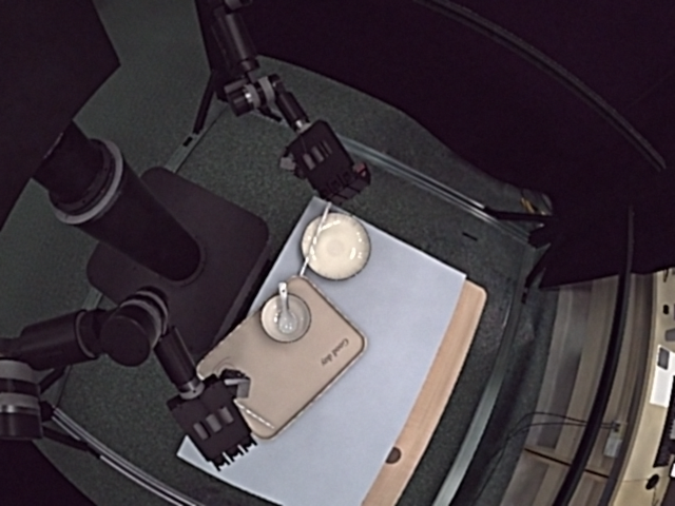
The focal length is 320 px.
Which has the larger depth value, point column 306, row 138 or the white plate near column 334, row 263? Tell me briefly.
I think the white plate near column 334, row 263.

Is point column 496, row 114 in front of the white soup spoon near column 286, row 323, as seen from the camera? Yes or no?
No.

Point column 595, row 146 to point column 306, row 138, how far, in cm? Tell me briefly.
~153 cm

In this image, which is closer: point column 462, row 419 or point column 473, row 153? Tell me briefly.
The closer one is point column 462, row 419.

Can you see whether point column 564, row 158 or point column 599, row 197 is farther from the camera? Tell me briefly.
Point column 564, row 158, I'd say.

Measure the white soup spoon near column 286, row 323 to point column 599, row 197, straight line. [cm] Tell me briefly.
~145 cm

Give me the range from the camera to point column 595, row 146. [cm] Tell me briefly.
The depth is 125 cm.

